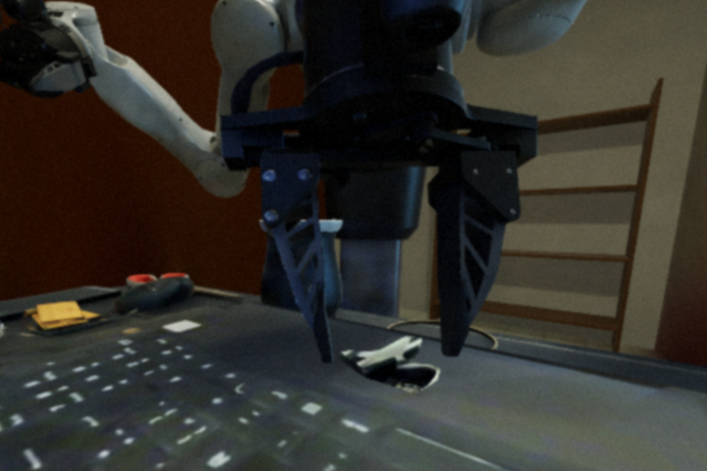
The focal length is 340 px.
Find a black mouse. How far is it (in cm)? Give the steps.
Location: (152, 293)
Edge pixels: (114, 307), (193, 283)
Size in pixels = sqrt((193 - 114)^2 + (307 - 283)^2) = 83 px
Physical size: about 9.1 cm
Distance = focal length * physical size / size in pixels = 340 * 9.1 / 83 = 37.3 cm
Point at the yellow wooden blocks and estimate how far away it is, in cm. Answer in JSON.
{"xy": [72, 311], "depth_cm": 34.5}
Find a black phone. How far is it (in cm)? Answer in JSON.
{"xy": [87, 296], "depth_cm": 41.9}
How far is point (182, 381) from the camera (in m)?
0.15
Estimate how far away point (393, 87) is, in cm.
12.8
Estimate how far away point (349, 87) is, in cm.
13.2
